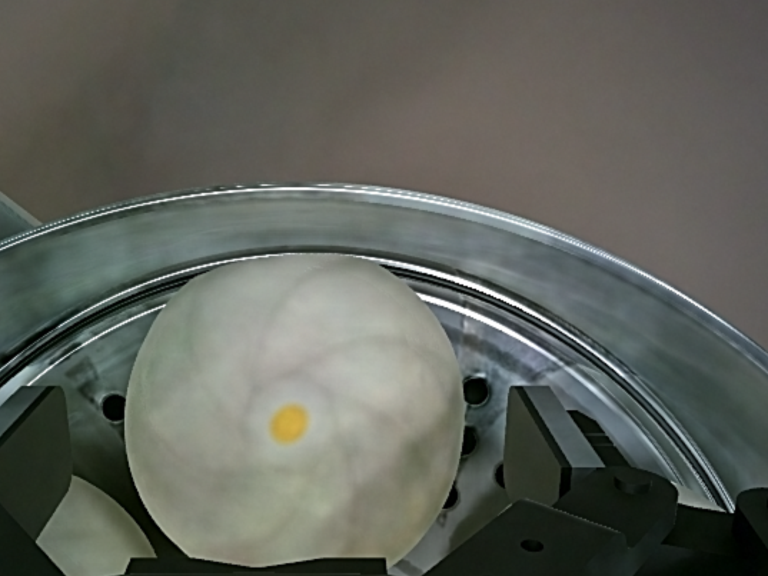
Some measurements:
Tell me the sideways offset of the grey pot at pixel (694, 462) relative to the end effector. [inches] right 4
how far do the fingers have to go forward to get to pixel (718, 10)
[inches] Leave out the unit. 9
From the wrist camera view, is pixel (212, 276) on the gripper's left side? Answer yes or no. Yes
How far in the gripper's pointing direction does pixel (212, 276) lie beyond the fingertips? [inches] Leave out the unit. 1
Tell me whether the grey pot at pixel (694, 462) is above or below the gripper axis in the wrist view, and how far. [inches] down 1
Tool tip moves 3 inches along its heading. Still short of the grey pot at pixel (694, 462) afterwards? Answer yes or no. No
